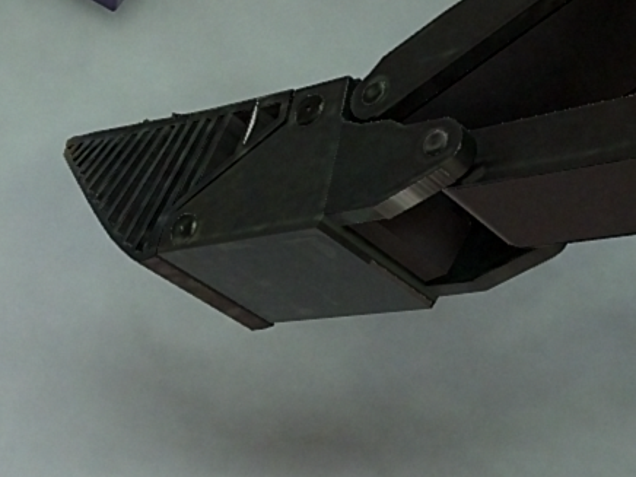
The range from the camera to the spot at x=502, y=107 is 16 centimeters.
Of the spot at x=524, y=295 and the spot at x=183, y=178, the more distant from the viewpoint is the spot at x=524, y=295.
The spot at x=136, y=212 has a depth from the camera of 18 centimeters.
